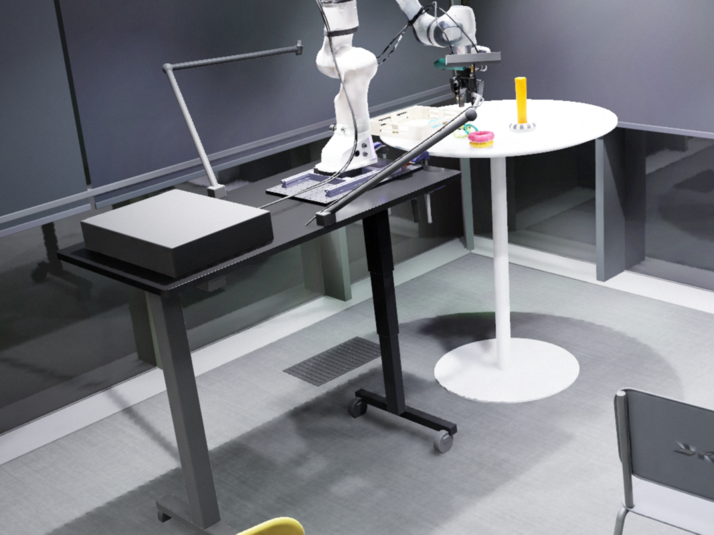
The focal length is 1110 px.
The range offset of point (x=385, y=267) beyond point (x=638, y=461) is 1.2 meters.
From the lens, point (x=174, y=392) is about 3.4 meters away.
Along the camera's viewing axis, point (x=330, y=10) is 3.6 meters out.
